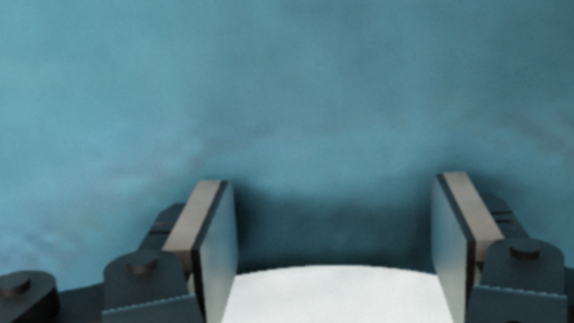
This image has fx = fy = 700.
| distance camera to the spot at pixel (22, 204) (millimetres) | 162 |
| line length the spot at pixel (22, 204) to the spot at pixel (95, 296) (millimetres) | 54 |
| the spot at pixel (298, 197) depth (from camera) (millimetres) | 159 |
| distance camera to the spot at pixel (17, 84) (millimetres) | 153 |
